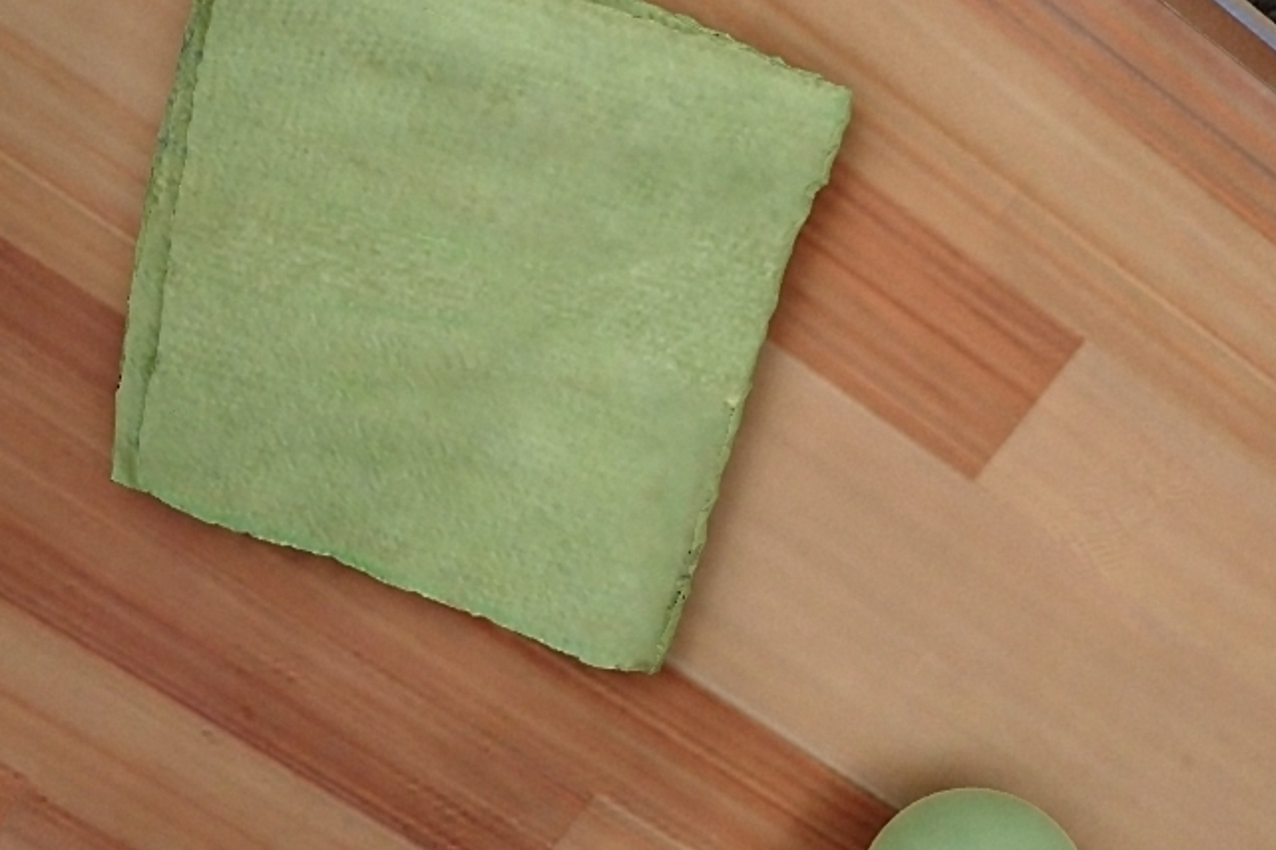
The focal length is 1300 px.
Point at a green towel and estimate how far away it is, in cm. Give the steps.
Location: (510, 180)
Edge pixels: (151, 171), (752, 373)
Size in pixels = √((752 - 151)² + (373 - 171)²) = 634 px
True size ≈ 10.1 cm
Distance from the camera = focal length × true size / size in pixels = 1300 × 10.1 / 634 = 20.7 cm
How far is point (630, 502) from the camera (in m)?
0.217
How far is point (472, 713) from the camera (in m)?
0.239
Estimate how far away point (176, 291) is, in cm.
21.0
